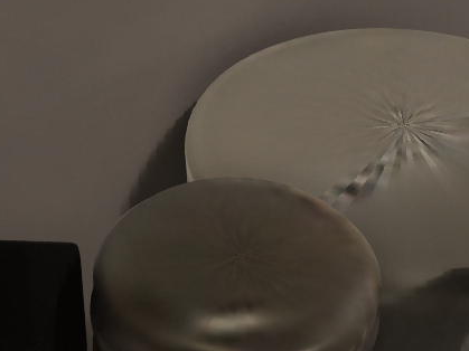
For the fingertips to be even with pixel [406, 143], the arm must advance 2.8 centimetres.
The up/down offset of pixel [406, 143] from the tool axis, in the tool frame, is 1.1 centimetres up.
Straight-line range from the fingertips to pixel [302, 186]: 2.0 centimetres.
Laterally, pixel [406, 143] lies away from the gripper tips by 1.6 centimetres right.
